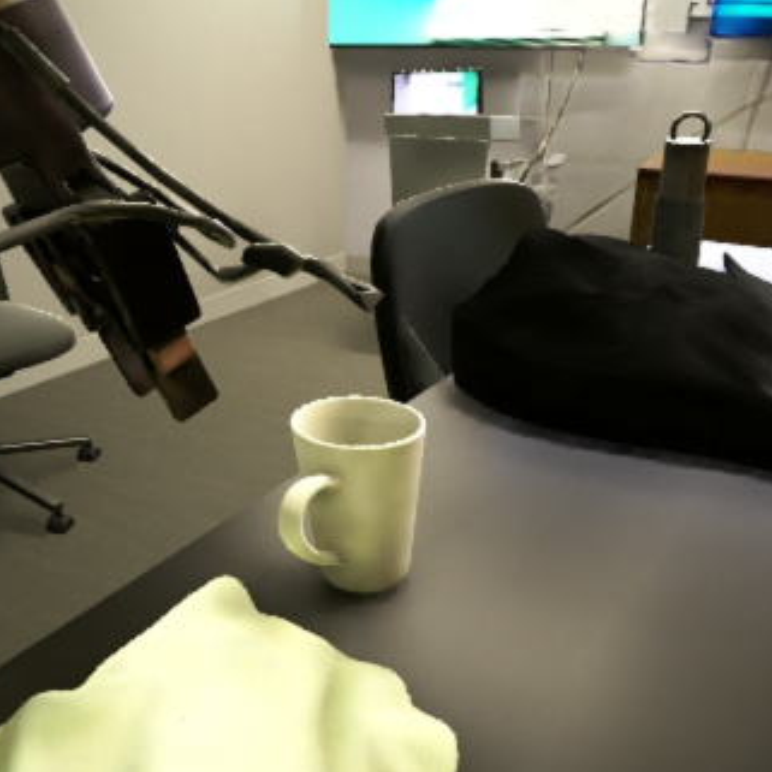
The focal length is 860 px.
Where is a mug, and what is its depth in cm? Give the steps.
Pixel: (371, 462)
Opposite edges: (339, 586), (361, 396)
Size in pixels = sqrt((361 - 339)^2 + (586 - 396)^2) = 191 px
Real size ≈ 12.5 cm
Distance from the camera = focal length * real size / size in pixels = 860 * 12.5 / 191 = 56.3 cm
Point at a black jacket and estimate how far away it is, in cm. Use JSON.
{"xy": [568, 311], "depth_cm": 86.2}
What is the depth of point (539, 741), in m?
0.446
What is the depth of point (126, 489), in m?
2.166
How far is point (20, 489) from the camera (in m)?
2.003
